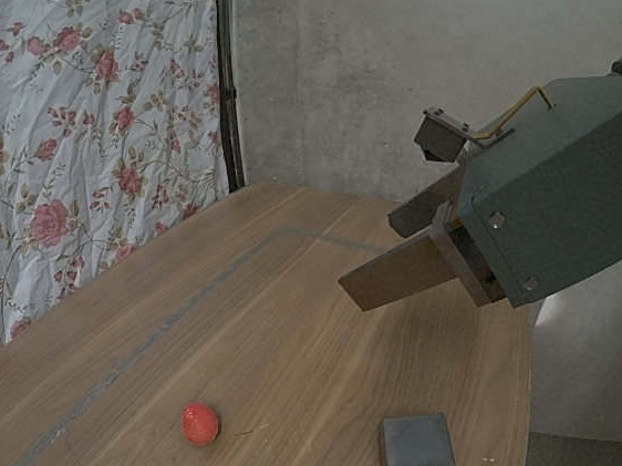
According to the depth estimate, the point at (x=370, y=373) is 0.306 m from the camera.
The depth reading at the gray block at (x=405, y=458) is 0.177 m.
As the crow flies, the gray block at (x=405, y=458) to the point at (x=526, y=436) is 0.152 m.
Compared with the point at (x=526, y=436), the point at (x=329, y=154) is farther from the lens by 0.558 m.
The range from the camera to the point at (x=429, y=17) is 0.472 m.
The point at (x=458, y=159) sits 0.179 m from the camera.
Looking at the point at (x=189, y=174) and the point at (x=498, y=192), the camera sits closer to the point at (x=498, y=192).
